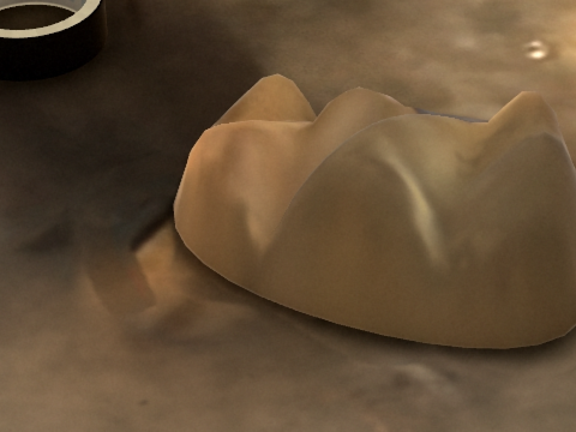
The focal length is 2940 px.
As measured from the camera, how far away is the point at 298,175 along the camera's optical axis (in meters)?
0.771

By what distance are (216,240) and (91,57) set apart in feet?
0.363

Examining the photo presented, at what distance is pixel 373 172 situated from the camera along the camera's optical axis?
73.9cm

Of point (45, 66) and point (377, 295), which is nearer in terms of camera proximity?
point (377, 295)

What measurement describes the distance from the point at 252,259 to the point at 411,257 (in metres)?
0.047

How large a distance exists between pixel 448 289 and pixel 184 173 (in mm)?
85

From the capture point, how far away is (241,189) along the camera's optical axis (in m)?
0.763

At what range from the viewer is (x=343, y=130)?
77.2 centimetres

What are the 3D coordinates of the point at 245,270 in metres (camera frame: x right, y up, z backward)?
(-0.011, -0.014, -0.765)

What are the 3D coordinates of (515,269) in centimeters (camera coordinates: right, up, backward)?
(5.7, -1.3, -73.6)

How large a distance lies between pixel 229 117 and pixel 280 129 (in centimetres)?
2.3

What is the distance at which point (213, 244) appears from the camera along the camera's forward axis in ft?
2.527

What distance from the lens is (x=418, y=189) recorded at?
29.33 inches

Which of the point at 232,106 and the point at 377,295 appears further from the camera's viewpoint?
the point at 232,106

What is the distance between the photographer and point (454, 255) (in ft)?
2.434

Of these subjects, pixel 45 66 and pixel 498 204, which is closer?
pixel 498 204

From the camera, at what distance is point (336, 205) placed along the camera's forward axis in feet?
2.432

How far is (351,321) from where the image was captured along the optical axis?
0.752 meters

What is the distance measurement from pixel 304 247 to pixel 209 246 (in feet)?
0.108

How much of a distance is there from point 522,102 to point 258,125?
0.070 metres

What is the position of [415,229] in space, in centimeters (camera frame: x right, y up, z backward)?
(3.2, -0.3, -74.0)
